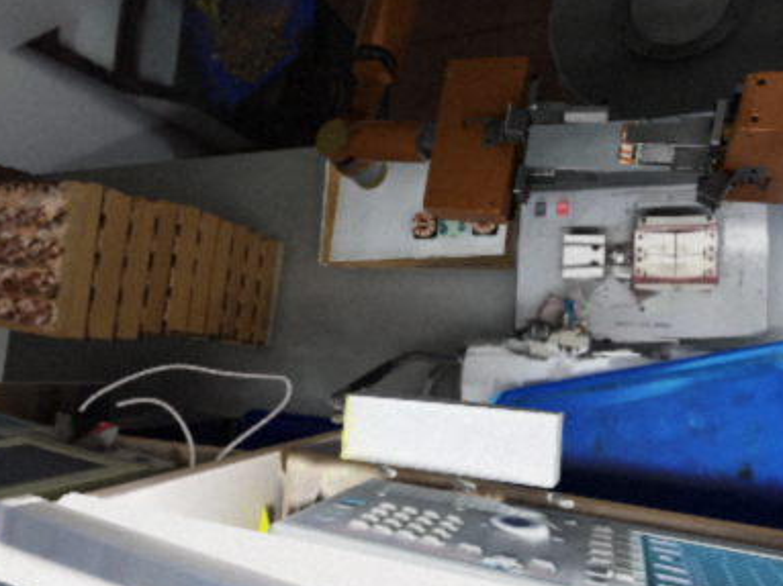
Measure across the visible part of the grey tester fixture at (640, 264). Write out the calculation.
Real span ≈ 18.7 cm
Opposite edges: (638, 185), (643, 344)
Apparent span = √((643 - 638)² + (344 - 185)²) = 159 px
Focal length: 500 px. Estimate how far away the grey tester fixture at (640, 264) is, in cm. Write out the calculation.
Distance = focal length · real span / apparent span = 500 · 18.7 / 159 = 58.8 cm
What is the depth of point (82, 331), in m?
0.562
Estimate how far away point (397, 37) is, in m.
0.597
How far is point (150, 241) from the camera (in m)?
0.626
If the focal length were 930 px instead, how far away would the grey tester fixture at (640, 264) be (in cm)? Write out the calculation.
Distance = focal length · real span / apparent span = 930 · 18.7 / 159 = 109.4 cm
